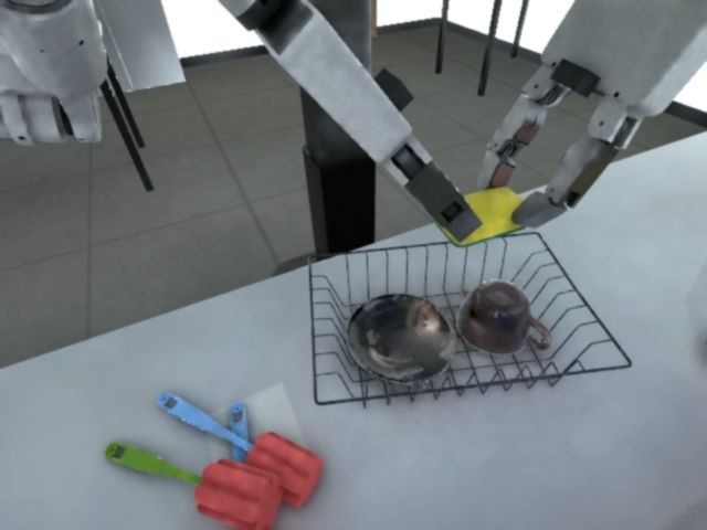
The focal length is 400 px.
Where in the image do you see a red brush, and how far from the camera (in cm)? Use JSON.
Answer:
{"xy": [239, 500], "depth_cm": 38.6}

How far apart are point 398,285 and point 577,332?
0.279m

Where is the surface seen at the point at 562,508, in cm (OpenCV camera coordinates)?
(22.7, 26.4, 43.4)

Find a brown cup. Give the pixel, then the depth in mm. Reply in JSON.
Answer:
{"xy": [479, 321], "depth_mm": 551}

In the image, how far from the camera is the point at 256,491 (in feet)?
1.269

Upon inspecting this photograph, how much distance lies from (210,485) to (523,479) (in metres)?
0.342

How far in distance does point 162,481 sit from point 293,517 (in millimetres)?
160

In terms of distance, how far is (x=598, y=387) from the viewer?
536 mm

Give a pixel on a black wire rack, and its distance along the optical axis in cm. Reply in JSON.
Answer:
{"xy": [313, 338], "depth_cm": 50.6}

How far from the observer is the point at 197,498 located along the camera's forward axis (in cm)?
40.2

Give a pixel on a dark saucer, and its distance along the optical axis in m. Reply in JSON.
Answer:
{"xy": [398, 332], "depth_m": 0.595}

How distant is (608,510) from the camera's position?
432mm

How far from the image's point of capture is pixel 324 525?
43.0 centimetres

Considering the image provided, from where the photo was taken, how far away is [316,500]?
0.447 m

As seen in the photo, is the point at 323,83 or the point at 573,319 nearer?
the point at 323,83

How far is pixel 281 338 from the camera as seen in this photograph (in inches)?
23.99

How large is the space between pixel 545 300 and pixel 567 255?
131 mm

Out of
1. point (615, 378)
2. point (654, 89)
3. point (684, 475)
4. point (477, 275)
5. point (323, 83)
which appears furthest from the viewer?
point (477, 275)

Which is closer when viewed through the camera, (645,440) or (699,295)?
(645,440)

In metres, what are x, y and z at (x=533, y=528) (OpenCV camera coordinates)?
(0.189, 0.277, 0.422)

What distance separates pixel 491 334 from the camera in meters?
0.547
